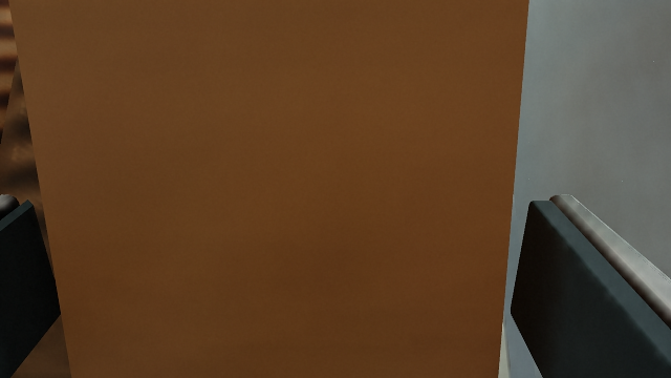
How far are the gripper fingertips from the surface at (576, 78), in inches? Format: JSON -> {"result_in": 15.4}
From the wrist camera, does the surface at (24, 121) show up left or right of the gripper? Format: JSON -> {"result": "left"}
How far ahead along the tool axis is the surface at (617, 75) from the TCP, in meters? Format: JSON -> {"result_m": 0.273}
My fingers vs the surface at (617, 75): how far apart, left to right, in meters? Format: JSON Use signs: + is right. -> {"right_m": 0.203}
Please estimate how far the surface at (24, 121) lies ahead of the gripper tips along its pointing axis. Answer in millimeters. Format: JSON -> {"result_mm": 71}
